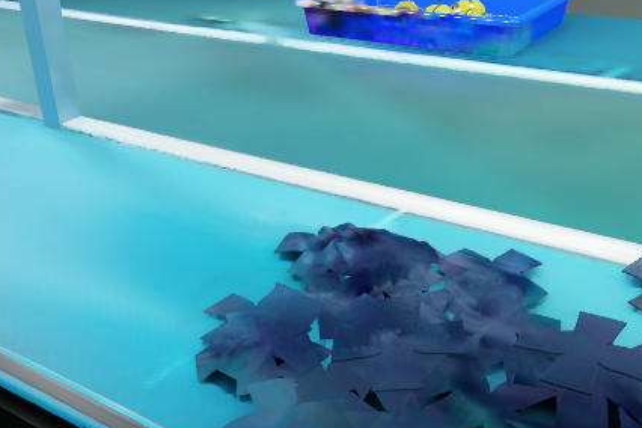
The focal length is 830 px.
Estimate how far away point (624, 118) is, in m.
1.15
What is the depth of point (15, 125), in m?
1.25
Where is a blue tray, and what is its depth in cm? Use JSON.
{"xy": [516, 20], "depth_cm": 140.2}
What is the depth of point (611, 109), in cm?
118.7
